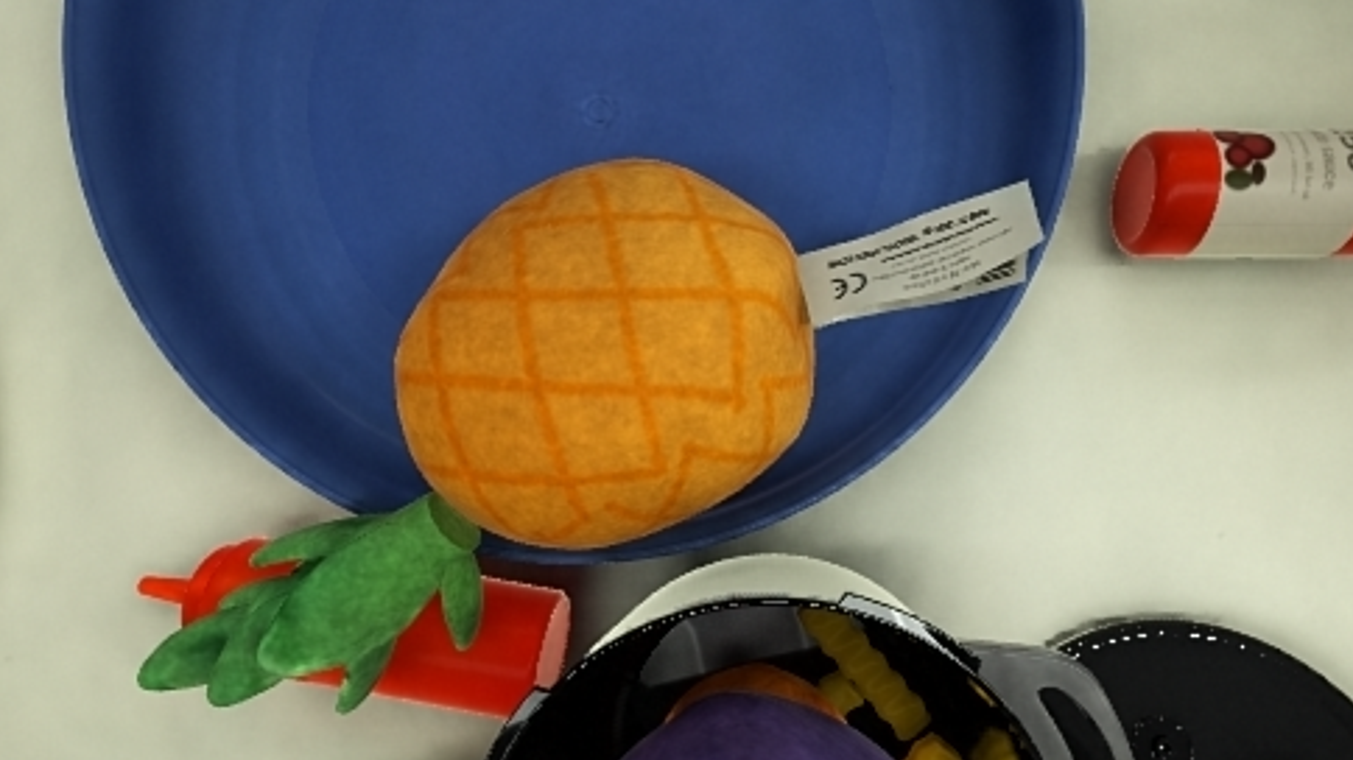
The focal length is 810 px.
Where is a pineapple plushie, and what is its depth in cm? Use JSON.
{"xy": [675, 392], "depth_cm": 15.3}
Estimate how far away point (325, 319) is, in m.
0.23
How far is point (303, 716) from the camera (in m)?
0.24
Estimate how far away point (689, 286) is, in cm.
15.5
